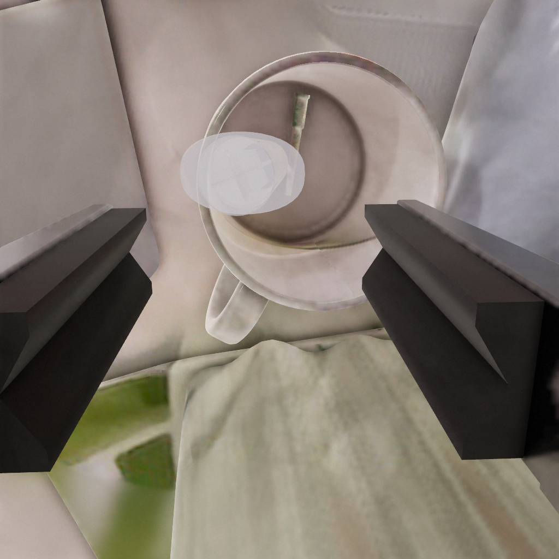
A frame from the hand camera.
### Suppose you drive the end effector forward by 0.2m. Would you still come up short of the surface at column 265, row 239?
no

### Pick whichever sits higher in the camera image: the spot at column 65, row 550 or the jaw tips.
the jaw tips

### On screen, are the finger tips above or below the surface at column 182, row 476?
above

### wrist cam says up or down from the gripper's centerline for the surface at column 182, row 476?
down

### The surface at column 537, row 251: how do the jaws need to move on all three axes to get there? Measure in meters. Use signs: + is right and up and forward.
0.096, -0.016, 0.055

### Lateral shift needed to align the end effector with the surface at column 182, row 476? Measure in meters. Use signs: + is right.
-0.031

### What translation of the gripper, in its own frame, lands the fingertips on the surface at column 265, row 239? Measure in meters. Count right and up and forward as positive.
0.004, -0.031, 0.146

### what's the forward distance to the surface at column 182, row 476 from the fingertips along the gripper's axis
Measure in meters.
0.064

